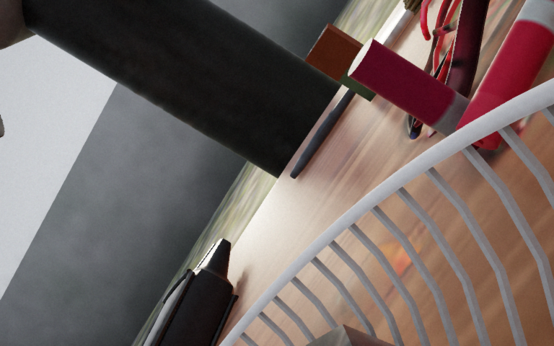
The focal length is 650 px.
**Could you check which is nearer to the camera, the paint brush at (346,96) or the white wire basket at (475,130)? Answer in JSON.**
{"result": "white wire basket"}

**what is distance of the red battery at (416,85) to the camera
Use mm. Answer in JSON.**
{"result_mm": 207}

**Which one is less deep in the scene, the surface at (63,16) or the black plastic casing at (205,293)? Answer in JSON.**
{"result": "black plastic casing at (205,293)"}

**Distance between the paint brush at (346,96) and the black plastic casing at (205,293) please
Use mm. Answer in JSON.**
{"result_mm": 163}

**what's the real distance the white wire basket at (475,130) to the red battery at (416,85)
Use mm. Answer in JSON.**
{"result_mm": 114}

